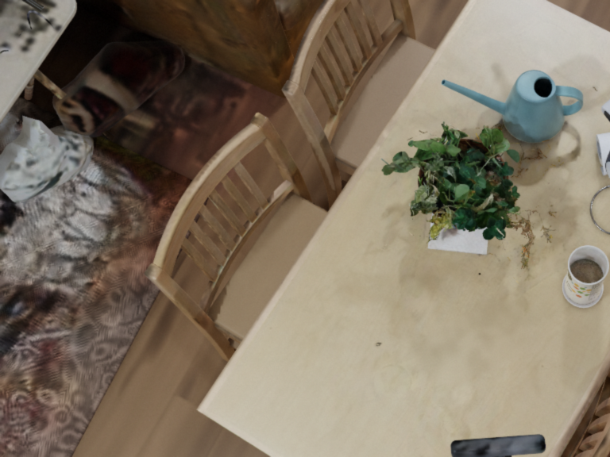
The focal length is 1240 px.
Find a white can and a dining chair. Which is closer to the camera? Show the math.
White can: at (582, 283), depth: about 267.1 cm
Dining chair: at (233, 305), depth: about 320.0 cm
Comparison: 267.1 < 320.0
Answer: white can
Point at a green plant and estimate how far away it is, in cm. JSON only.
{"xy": [440, 186], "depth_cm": 278.2}
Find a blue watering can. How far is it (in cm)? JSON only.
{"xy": [534, 117], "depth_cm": 287.2}
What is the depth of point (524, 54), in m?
3.05
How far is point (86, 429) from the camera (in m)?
3.56
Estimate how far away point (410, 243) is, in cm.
291.4
